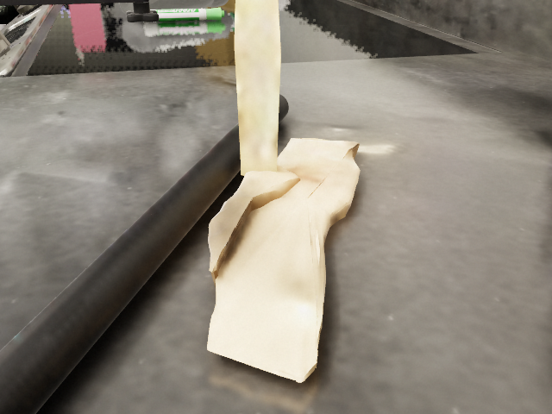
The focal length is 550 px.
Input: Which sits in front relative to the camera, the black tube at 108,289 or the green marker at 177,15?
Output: black tube
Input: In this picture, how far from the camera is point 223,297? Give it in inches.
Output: 8.4
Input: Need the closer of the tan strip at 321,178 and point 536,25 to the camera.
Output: tan strip at 321,178
